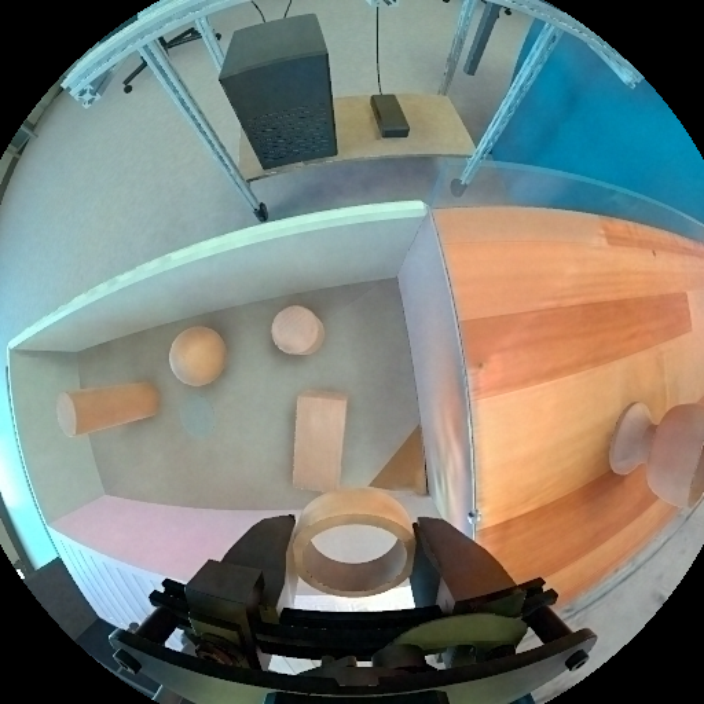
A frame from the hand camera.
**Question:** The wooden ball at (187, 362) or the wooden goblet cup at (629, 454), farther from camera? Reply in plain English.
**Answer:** Of the wooden ball at (187, 362) and the wooden goblet cup at (629, 454), the one with the larger depth is the wooden ball.

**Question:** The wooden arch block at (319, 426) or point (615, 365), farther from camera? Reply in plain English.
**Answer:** Of the wooden arch block at (319, 426) and point (615, 365), the one with the larger depth is the wooden arch block at (319, 426).

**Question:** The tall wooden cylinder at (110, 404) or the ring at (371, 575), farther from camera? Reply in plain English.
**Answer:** Of the tall wooden cylinder at (110, 404) and the ring at (371, 575), the one with the larger depth is the tall wooden cylinder.

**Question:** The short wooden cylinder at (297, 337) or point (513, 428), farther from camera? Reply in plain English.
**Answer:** Of the short wooden cylinder at (297, 337) and point (513, 428), the one with the larger depth is the short wooden cylinder at (297, 337).

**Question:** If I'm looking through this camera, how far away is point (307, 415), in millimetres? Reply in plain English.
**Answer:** Measured from the camera, point (307, 415) is 158 millimetres away.

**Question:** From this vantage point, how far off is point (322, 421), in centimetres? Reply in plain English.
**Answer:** Point (322, 421) appears at a camera distance of 15.8 centimetres.

